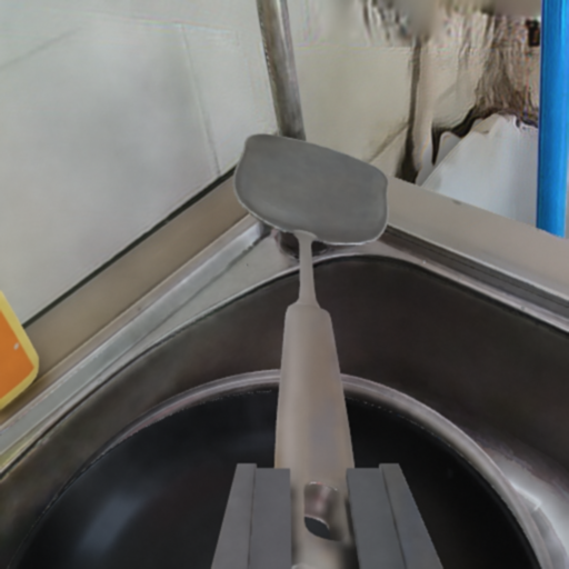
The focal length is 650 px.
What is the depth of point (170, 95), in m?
0.532
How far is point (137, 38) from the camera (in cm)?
48.7
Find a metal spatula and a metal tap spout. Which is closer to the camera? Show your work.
Metal spatula: at (311, 382), depth ≈ 19.1 cm
Metal tap spout: at (285, 73), depth ≈ 43.2 cm
Compare the depths: 19.1 < 43.2
Closer: metal spatula
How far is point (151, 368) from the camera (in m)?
0.492
